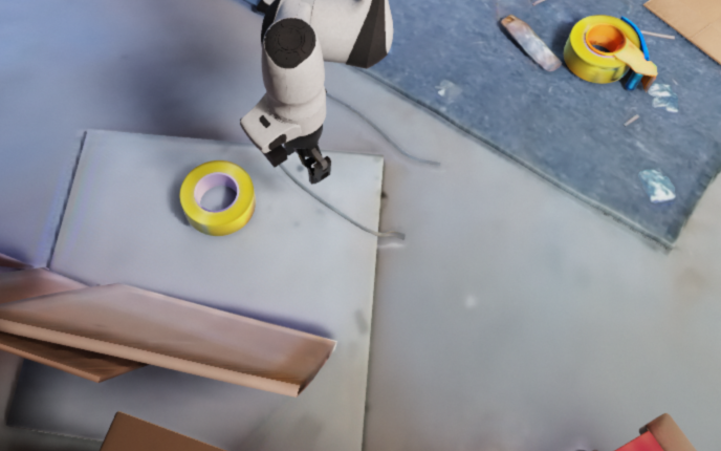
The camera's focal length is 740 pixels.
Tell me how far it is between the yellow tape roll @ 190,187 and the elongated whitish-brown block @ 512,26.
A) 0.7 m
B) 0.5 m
A) 0.7 m
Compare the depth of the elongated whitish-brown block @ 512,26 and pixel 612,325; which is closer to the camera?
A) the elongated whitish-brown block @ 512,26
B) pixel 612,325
B) pixel 612,325
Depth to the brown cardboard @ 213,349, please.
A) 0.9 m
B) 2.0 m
A) 0.9 m
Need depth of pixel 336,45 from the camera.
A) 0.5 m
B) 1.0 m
B) 1.0 m
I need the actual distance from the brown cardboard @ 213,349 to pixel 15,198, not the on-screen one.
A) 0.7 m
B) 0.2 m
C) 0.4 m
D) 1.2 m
A) 0.7 m
